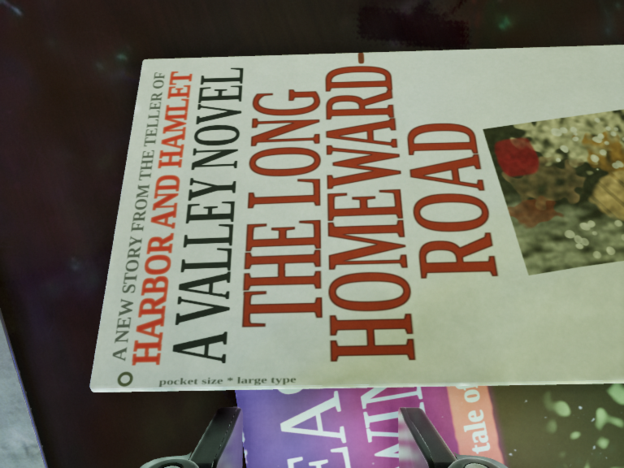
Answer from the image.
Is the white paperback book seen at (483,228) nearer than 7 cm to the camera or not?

No.

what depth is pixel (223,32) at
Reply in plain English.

Roughly 17.7 cm.

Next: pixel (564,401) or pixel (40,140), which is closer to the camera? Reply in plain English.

Pixel (564,401) is the nearer one.

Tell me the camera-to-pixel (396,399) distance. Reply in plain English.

Close to 13.8 cm.

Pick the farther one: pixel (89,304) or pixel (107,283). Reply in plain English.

That would be pixel (89,304).

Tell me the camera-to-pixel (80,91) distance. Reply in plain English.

It's about 17.4 cm away.

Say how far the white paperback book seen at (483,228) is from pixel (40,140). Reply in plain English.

Approximately 16.9 cm.

